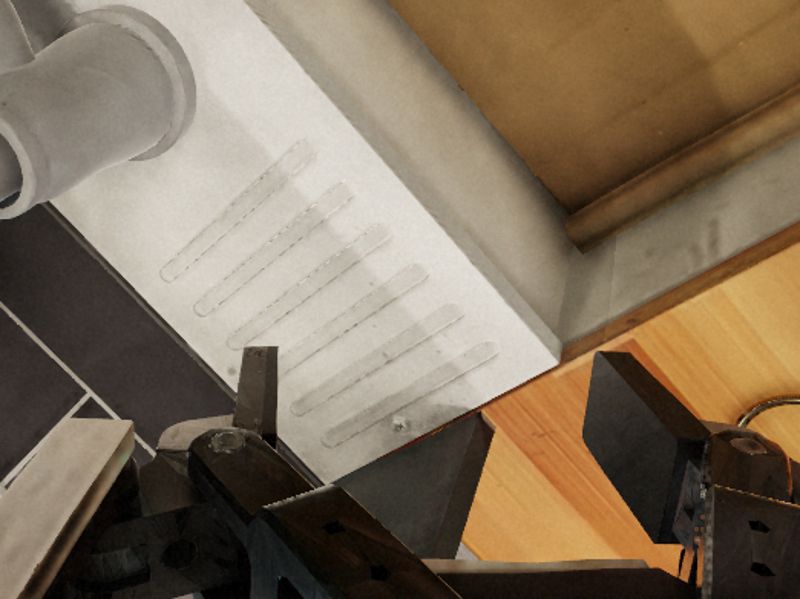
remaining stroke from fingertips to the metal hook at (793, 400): 5.2 centimetres.
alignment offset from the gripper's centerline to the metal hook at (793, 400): Right 12.1 centimetres; down 3.7 centimetres.
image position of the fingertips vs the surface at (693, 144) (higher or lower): Lower.
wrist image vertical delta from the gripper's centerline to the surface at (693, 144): Up 2.6 centimetres.
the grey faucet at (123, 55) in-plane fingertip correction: Left 7.8 centimetres; up 6.2 centimetres.
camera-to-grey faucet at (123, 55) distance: 23.9 centimetres.
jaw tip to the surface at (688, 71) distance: 19.4 centimetres.
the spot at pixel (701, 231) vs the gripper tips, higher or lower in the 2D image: Higher.
